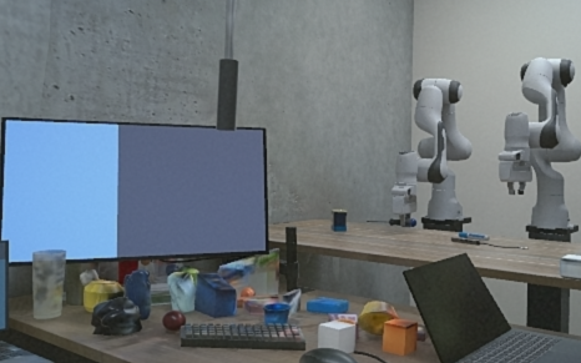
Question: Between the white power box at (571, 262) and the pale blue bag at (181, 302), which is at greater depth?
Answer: pale blue bag

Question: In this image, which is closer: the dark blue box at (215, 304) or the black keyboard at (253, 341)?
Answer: black keyboard

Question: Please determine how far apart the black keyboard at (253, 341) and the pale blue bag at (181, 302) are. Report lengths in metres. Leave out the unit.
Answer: 0.36

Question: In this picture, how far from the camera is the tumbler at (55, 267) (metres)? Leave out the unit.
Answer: 1.48

